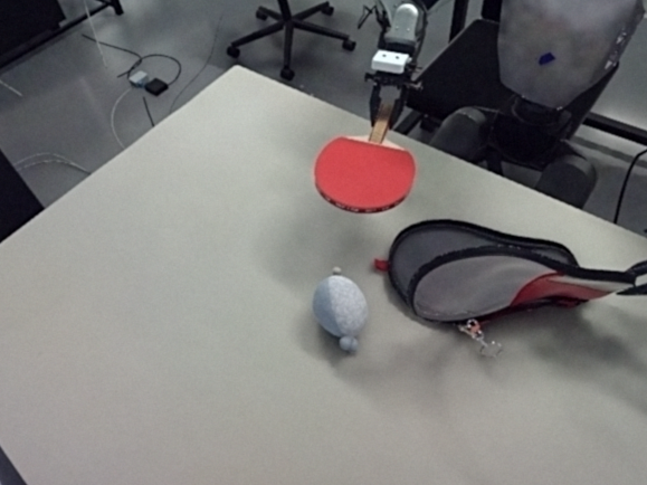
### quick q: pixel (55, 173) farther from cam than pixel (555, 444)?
yes

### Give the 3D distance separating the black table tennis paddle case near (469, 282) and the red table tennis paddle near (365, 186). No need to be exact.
20cm

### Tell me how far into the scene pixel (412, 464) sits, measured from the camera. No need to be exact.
65cm

